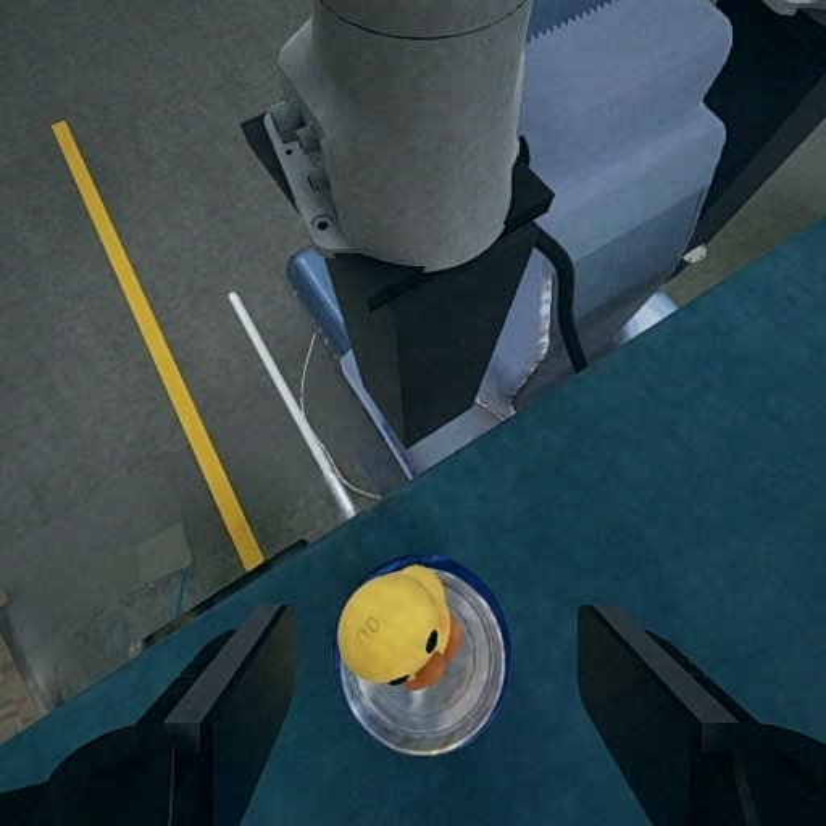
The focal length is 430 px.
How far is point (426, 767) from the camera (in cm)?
22.9
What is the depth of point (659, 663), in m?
0.069
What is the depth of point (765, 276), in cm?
32.6
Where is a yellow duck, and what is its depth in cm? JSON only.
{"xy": [396, 613], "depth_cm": 11.7}
